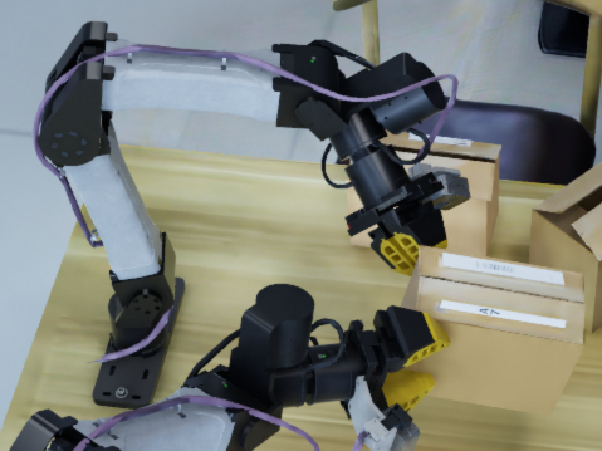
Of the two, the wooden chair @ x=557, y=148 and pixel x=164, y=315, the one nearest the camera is pixel x=164, y=315.
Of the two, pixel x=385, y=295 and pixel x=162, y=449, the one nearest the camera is pixel x=162, y=449.
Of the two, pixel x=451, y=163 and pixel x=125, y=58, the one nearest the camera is pixel x=125, y=58.
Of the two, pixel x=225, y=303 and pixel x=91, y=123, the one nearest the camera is pixel x=91, y=123.
